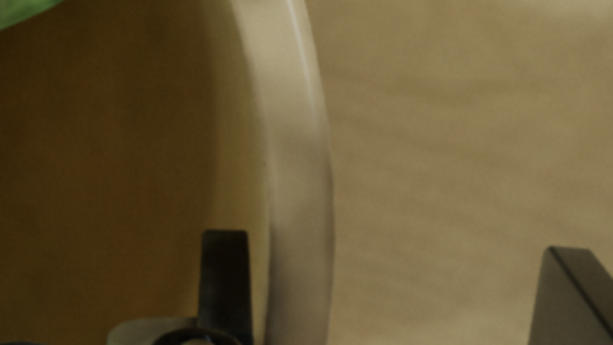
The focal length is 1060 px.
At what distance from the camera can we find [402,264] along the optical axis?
0.971ft

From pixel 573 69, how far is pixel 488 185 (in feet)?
0.12

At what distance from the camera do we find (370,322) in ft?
0.99

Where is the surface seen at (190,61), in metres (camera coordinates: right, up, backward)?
(-0.025, 0.023, -0.222)

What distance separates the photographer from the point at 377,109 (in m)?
0.28

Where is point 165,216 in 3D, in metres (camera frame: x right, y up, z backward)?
(-0.032, -0.010, -0.241)

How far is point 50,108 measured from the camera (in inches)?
10.46

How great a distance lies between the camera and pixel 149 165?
0.24 metres

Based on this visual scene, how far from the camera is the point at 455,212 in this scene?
0.29m

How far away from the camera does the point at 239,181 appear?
20.7cm

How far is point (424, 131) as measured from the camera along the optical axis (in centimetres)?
28.3

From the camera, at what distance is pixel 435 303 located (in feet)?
0.98

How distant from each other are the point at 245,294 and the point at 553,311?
0.168 feet

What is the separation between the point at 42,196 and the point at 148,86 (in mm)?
52

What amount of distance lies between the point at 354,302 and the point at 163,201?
0.08m

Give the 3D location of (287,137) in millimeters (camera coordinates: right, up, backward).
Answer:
(-3, 5, -150)
